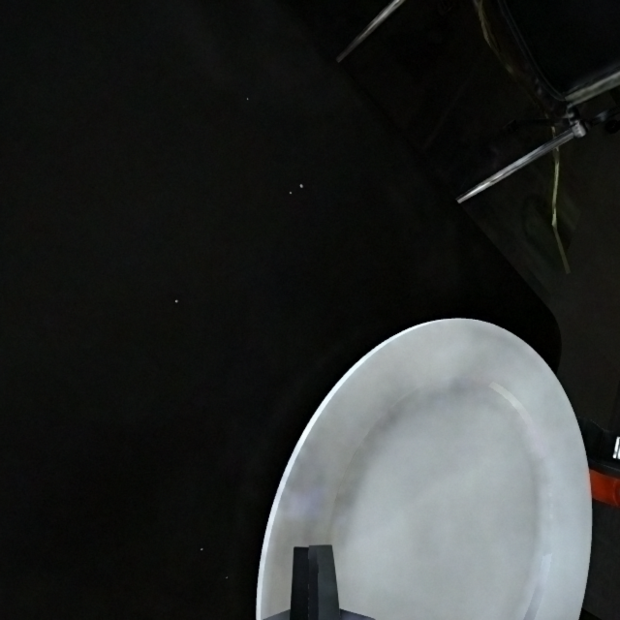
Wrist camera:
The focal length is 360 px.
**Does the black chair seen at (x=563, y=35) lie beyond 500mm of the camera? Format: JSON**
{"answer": true}

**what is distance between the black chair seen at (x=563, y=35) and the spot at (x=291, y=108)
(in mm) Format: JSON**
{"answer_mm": 967}

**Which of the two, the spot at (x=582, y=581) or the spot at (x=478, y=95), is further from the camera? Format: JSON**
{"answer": "spot at (x=478, y=95)"}

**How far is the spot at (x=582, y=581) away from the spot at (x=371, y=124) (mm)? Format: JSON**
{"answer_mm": 255}

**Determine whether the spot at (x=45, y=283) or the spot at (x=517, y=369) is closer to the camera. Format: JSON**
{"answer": "spot at (x=45, y=283)"}

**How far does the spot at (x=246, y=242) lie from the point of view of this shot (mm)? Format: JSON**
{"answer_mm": 133}

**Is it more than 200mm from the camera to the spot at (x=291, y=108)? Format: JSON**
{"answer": false}

